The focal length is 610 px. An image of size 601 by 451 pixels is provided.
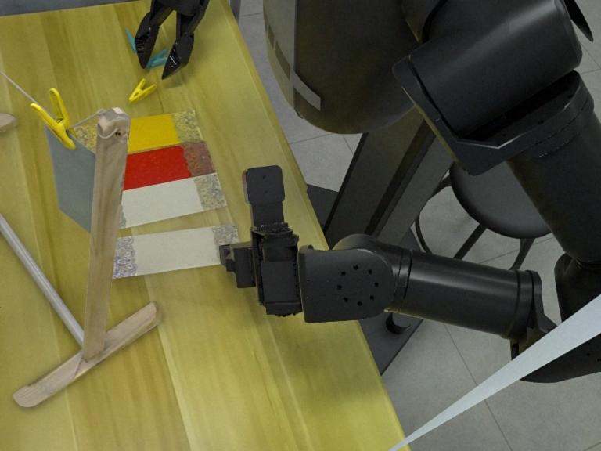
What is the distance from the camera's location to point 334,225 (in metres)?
1.363

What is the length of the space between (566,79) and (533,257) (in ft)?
5.159

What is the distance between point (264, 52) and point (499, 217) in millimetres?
1152

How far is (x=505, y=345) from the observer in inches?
71.41

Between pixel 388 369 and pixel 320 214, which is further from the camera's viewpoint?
pixel 388 369

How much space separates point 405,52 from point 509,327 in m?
0.313

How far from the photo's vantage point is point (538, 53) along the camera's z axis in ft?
1.547

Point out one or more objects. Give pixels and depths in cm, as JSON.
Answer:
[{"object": "wooden drying stand", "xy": [111, 150], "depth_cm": 54.7}, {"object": "red rectangular strip", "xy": [137, 171], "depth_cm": 102.9}, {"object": "yellow clothes clip", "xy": [141, 94], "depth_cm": 109.6}, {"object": "white rectangular strip", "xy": [138, 200], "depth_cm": 100.2}, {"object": "yellow rectangular strip", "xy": [188, 126], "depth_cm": 109.2}]

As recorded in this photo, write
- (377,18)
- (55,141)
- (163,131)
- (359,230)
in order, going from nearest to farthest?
(377,18) < (55,141) < (163,131) < (359,230)

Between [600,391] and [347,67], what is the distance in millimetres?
1564

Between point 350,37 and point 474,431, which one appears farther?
point 474,431

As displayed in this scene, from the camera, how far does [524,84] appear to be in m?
0.488

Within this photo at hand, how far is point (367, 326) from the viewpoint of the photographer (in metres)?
1.464

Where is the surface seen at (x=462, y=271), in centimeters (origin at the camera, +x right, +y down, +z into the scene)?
(17.7, 5.0, 67.4)

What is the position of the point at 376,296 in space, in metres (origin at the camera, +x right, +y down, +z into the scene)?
(0.079, 0.073, 0.636)

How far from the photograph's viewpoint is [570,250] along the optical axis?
0.598 m

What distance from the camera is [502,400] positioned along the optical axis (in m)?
1.728

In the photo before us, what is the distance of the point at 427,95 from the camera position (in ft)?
1.647
